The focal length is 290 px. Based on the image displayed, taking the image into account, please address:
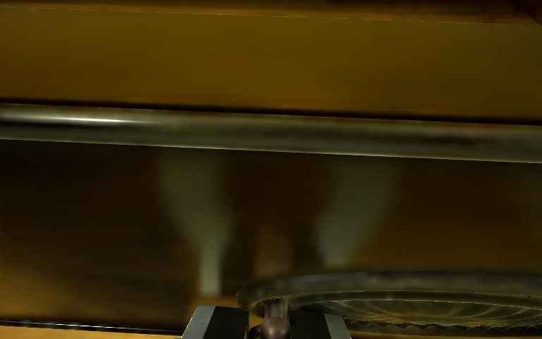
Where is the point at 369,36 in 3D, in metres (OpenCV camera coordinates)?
(0.012, -0.017, 0.036)

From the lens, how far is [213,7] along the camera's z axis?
11.81 inches

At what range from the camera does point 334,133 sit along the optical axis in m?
0.026

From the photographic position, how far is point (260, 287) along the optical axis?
6.7 cm

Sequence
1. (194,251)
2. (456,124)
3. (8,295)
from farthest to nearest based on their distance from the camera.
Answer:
(8,295) > (194,251) > (456,124)

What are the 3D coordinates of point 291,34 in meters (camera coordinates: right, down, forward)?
(0.003, -0.017, 0.036)

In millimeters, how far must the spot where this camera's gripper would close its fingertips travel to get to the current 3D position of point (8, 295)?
83

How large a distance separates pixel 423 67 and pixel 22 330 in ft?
2.771

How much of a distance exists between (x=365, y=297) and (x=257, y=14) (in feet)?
0.964

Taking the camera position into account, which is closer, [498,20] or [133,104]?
[133,104]

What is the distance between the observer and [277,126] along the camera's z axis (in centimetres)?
2.6

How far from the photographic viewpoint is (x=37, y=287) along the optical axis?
0.267ft

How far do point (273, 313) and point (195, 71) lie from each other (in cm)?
6.4

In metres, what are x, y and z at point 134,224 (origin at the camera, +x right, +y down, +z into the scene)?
(-0.023, 0.009, 0.047)

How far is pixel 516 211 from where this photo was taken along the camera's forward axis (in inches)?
1.53

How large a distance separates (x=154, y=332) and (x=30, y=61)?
0.123 m

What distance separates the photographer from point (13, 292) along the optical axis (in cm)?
8.7

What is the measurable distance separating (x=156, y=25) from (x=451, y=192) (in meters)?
0.044

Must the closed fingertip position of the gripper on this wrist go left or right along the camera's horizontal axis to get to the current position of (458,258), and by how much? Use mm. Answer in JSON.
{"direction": "right", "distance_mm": 35}

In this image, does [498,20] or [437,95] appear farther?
[498,20]

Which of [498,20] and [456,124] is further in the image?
[498,20]

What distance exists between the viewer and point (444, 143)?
0.026 meters

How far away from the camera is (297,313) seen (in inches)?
3.07

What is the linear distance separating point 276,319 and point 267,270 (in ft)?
0.063

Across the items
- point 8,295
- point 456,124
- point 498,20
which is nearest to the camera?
point 456,124

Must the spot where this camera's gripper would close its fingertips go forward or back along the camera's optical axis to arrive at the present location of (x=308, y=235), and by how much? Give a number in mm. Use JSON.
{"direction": "back", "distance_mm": 37}

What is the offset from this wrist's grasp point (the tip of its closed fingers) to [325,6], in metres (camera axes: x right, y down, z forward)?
(0.059, -0.221, 0.220)
